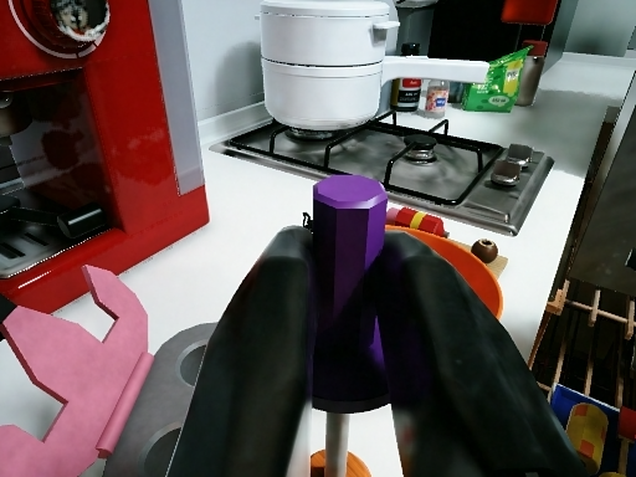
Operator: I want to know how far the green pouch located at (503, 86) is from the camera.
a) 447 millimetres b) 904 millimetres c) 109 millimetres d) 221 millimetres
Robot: b)
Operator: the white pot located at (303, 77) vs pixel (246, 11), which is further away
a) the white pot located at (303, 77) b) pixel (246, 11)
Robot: b)
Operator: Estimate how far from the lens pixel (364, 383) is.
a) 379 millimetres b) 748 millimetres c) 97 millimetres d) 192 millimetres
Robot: c)
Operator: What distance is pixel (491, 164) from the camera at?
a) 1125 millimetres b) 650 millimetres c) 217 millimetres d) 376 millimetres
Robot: b)
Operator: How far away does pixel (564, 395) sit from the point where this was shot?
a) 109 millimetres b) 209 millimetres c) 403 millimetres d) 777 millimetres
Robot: c)
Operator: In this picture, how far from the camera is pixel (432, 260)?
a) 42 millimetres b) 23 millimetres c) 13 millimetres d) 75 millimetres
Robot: d)
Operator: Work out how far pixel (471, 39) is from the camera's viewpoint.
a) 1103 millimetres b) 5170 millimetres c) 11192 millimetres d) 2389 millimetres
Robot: a)
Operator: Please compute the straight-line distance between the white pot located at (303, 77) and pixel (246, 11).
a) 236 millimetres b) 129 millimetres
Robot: a)
